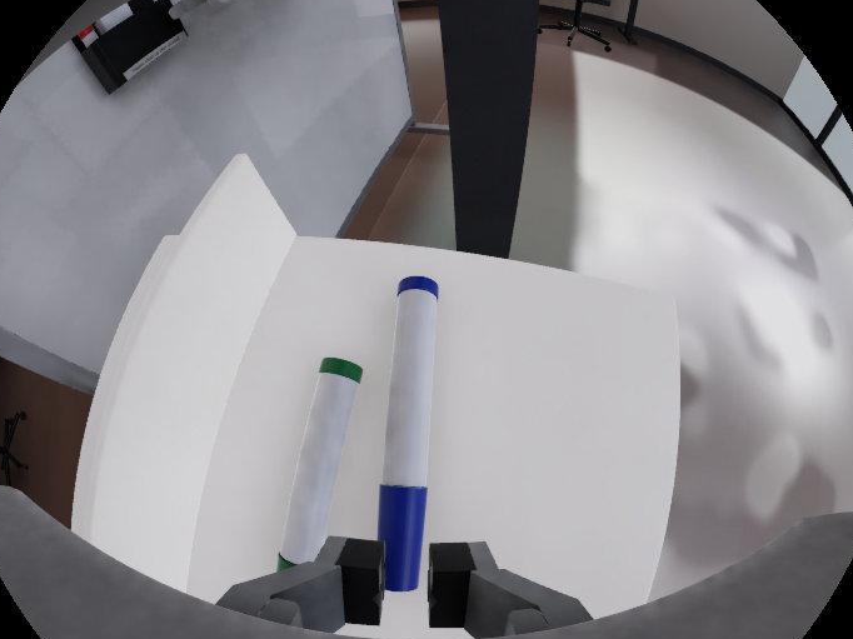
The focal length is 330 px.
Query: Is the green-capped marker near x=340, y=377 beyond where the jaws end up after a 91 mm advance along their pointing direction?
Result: Nope.
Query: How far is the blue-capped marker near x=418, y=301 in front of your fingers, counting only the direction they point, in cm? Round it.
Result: 5 cm.
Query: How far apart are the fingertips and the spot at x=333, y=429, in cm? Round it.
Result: 6 cm.
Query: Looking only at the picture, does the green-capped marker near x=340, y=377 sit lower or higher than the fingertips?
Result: Higher.
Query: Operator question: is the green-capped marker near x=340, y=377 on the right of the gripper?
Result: Nope.
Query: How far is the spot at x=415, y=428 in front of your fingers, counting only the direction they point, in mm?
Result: 42 mm.
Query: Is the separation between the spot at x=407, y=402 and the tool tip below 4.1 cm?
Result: Nope.
